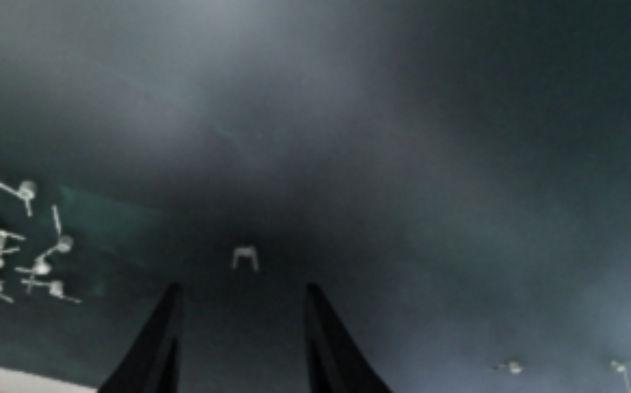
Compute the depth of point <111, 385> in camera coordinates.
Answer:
That's 6.4 cm.
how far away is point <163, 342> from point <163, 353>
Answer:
The distance is about 0.3 cm.
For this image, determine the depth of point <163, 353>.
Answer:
I'd estimate 8.0 cm.
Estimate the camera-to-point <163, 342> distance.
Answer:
It's roughly 7.9 cm from the lens.
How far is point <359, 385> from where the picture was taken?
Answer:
Its depth is about 7.6 cm.
